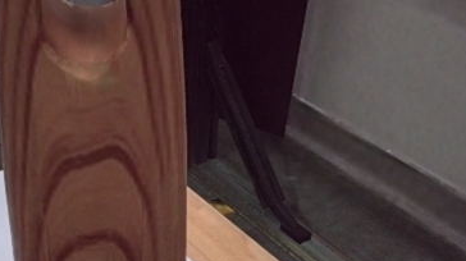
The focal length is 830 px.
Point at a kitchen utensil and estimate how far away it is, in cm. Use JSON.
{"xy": [108, 106], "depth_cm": 9.2}
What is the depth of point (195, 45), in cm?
168.4
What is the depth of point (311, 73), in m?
1.945
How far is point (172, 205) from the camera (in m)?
0.104
